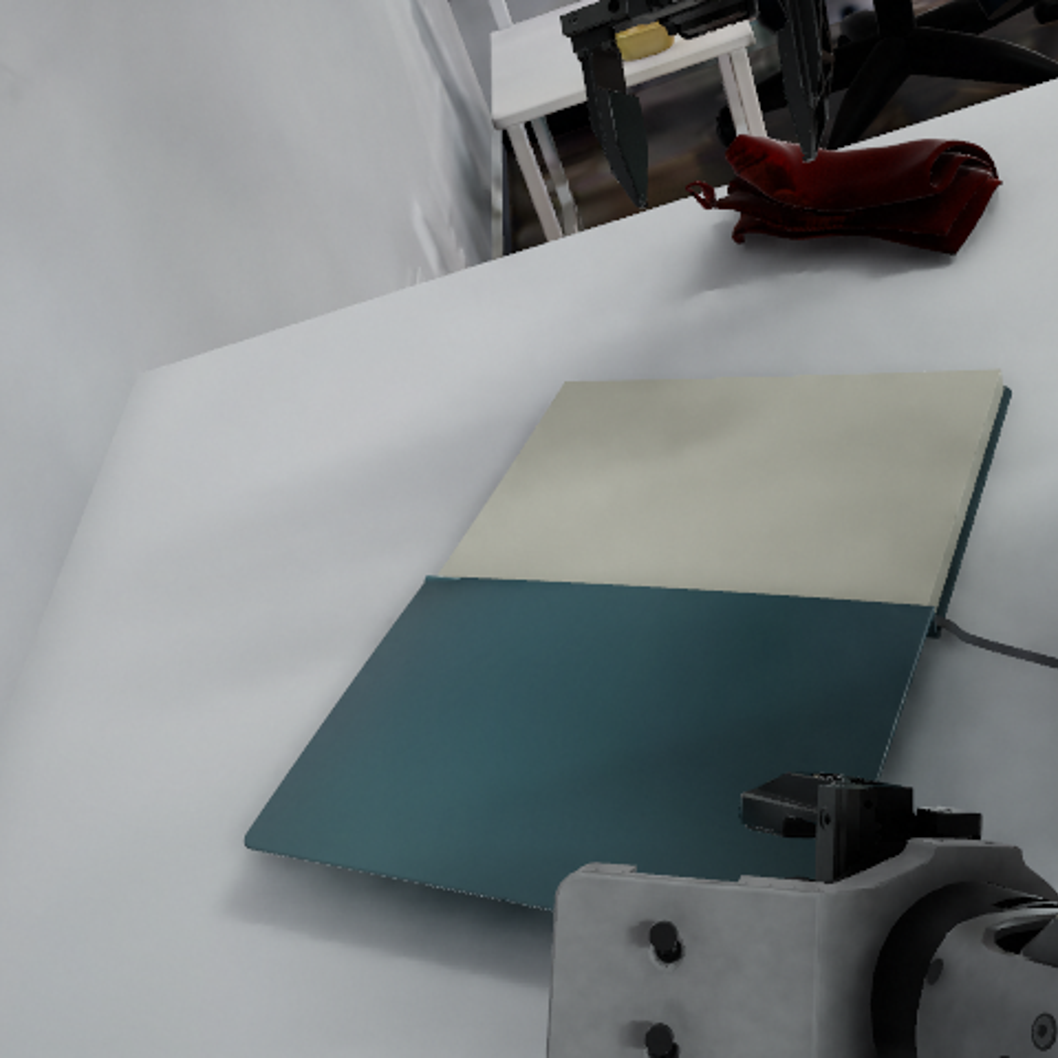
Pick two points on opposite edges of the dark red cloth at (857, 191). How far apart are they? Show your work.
True span ≈ 14.8 cm
Edges: (690, 183), (989, 199)
Apparent span = √((989 - 690)² + (199 - 183)²) = 299 px
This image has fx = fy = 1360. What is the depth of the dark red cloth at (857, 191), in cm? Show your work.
Depth = focal length × true span / apparent span = 1360 × 14.8 / 299 = 67.3 cm
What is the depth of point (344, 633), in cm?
59.5
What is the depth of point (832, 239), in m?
0.72
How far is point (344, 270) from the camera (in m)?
1.42
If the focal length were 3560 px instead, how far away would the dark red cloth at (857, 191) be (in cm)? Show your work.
Depth = focal length × true span / apparent span = 3560 × 14.8 / 299 = 176.2 cm
